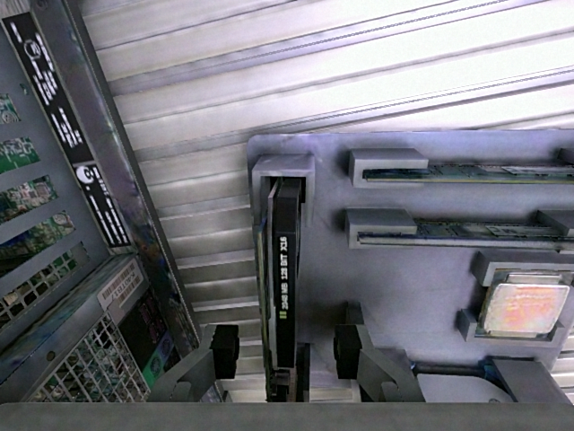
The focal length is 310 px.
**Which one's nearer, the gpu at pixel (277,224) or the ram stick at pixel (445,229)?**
gpu

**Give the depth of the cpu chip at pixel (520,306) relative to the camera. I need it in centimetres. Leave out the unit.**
18.9

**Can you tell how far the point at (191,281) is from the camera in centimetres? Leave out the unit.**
22.8

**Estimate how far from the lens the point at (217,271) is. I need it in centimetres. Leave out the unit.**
22.2

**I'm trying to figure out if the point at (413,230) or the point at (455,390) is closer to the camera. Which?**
point at (413,230)

